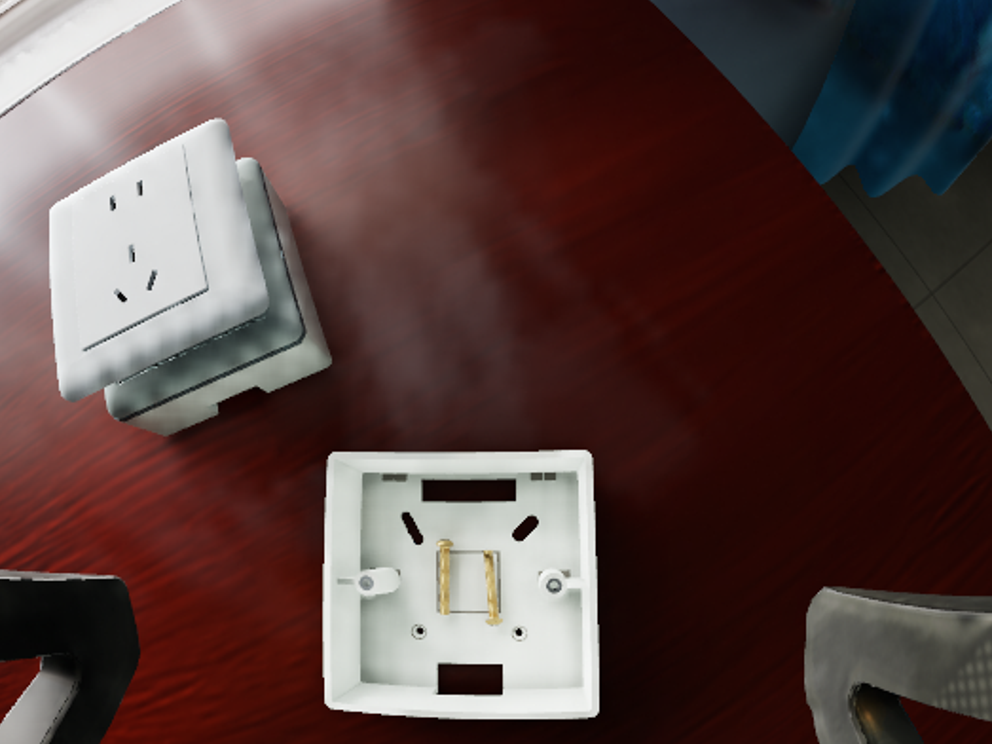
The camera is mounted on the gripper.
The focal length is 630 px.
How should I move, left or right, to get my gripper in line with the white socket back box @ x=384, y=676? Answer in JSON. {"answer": "left"}
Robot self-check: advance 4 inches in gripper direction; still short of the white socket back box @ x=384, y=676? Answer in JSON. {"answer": true}
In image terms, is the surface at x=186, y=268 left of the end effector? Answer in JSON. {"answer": true}
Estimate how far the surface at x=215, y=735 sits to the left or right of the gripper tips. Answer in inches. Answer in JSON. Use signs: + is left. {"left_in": 4.5}
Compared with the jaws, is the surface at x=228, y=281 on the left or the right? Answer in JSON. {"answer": "left"}
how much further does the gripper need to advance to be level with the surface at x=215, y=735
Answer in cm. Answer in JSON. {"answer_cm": 11.8}
